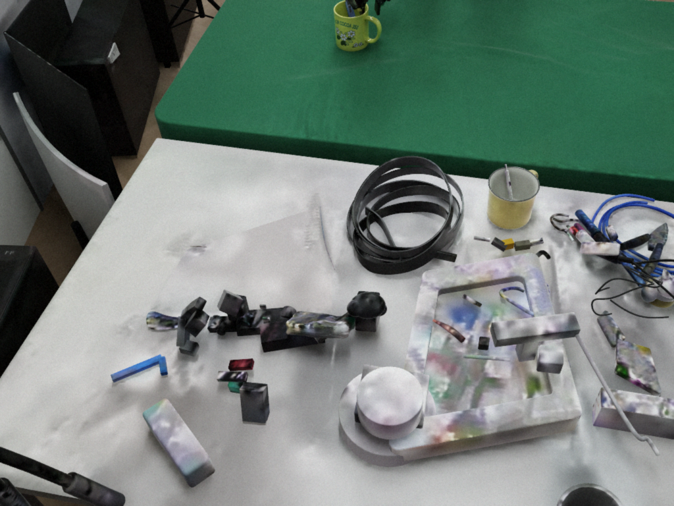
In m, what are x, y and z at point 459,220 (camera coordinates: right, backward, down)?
(0.232, -1.331, -0.062)

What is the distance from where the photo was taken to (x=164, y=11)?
9.284 ft

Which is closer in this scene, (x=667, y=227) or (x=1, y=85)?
(x=667, y=227)

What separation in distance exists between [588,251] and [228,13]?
1187 millimetres

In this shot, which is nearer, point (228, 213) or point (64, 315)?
point (64, 315)

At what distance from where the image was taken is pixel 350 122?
158.6cm

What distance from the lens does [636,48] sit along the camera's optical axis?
5.549 ft

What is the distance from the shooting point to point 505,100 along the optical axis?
5.262ft

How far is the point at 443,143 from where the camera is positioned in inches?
59.93

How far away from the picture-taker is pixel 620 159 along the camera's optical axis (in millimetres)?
1457

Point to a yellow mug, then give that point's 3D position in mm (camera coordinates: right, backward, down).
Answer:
(497, 209), at (307, -1349, -84)

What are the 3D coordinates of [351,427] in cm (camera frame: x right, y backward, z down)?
(2.3, -107.7, 26.7)

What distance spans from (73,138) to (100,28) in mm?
492

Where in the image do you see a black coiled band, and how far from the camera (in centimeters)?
(413,189), 144.6 centimeters

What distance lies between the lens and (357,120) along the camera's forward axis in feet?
5.216

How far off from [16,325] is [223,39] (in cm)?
88.0

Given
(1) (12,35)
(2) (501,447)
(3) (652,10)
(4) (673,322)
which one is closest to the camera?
(2) (501,447)

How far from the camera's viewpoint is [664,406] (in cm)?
105.3

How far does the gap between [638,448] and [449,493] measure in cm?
29.9

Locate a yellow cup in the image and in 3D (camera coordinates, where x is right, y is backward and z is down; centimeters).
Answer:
(356, 31), at (4.8, -172.6, -54.3)
